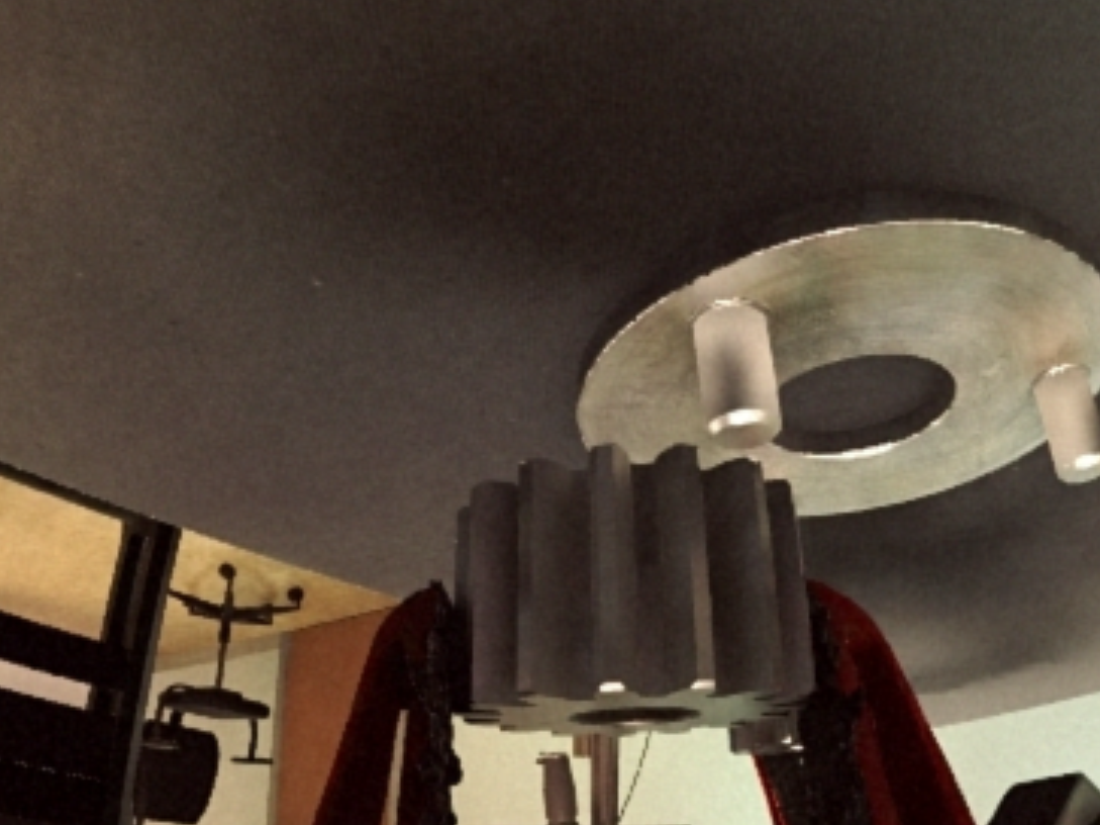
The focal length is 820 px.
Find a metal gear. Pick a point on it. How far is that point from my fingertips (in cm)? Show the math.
Where the fingertips would meet: at (623, 617), depth ≈ 10.4 cm
Metal gear: at (704, 592), depth ≈ 7.6 cm
Ahead = object depth − fingertip depth = 7.6 − 10.4 = -2.8 cm
Right of the fingertips ≈ 0.5 cm
Down from the fingertips ≈ -0.8 cm
Straight-line distance = √(ahead² + right² + down²) = √((-2.8)² + 0.5² + (-0.8)²) = 3.0 cm
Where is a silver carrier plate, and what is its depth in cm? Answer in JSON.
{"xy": [986, 295], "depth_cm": 14.6}
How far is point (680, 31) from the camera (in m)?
0.11
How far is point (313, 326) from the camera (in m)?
0.17
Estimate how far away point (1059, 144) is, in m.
0.12
